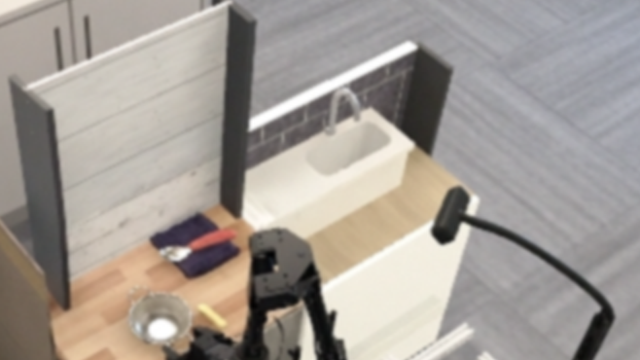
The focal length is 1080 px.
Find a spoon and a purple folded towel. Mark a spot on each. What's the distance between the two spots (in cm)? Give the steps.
Spoon: pixel (212, 237), depth ≈ 176.3 cm
Purple folded towel: pixel (196, 260), depth ≈ 175.1 cm
Gap across the image ≈ 4.5 cm
Depth gap = 176.3 - 175.1 = 1.2 cm
Straight-line distance = √(gap across the image² + depth gap²) = √(4.5² + 1.2²) = 4.7 cm
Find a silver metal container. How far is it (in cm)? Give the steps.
Position in the image: (167, 313)
Edge pixels: (130, 309), (189, 328)
Size in the image = √((189 - 130)² + (328 - 309)²) = 62 px
Physical size ≈ 9.5 cm
Depth = focal length × physical size / size in the image = 1080 × 9.5 / 62 = 165.5 cm
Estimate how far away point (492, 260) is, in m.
2.595
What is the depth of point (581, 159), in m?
2.839
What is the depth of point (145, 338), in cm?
164.9
